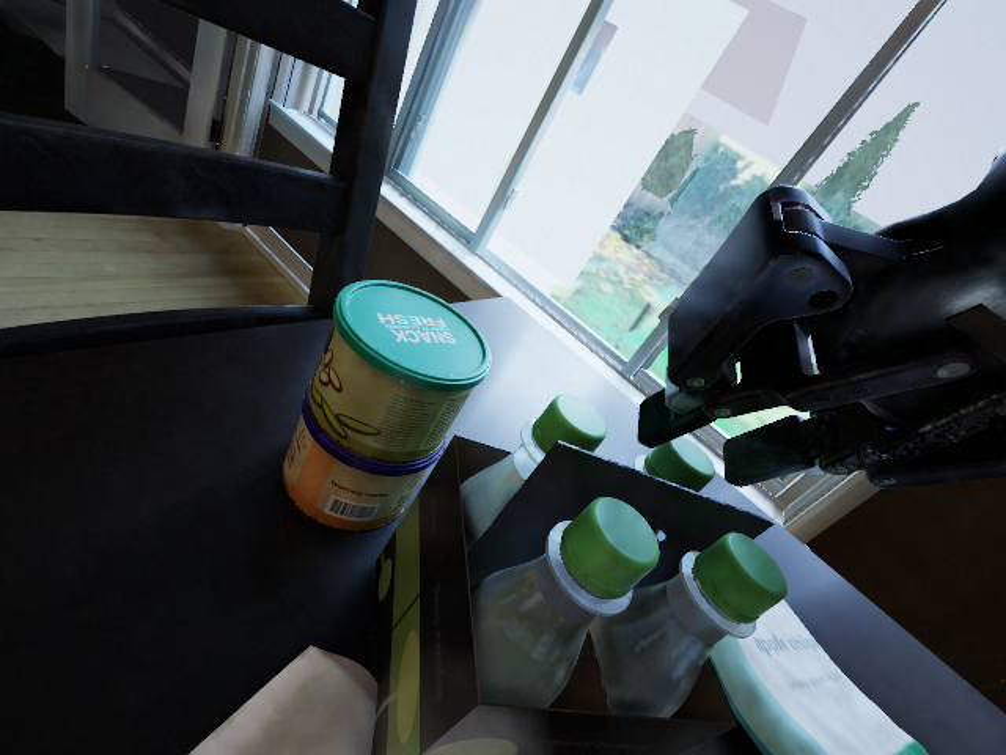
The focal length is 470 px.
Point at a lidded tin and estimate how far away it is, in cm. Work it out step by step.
Pixel: (332, 488)
Opposite edges: (284, 459), (403, 510)
Apparent size = sqrt((403 - 284)**2 + (510 - 459)**2) = 129 px
True size ~ 7.8 cm
Distance from the camera = focal length * true size / apparent size = 470 * 7.8 / 129 = 28.4 cm
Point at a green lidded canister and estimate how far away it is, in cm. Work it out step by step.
Pixel: (376, 416)
Opposite edges: (314, 375), (445, 435)
Apparent size = sqrt((445 - 314)**2 + (435 - 375)**2) = 144 px
True size ~ 7.7 cm
Distance from the camera = focal length * true size / apparent size = 470 * 7.7 / 144 = 25.1 cm
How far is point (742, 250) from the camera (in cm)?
12.0
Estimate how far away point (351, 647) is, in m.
0.234
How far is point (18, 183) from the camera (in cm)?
26.0
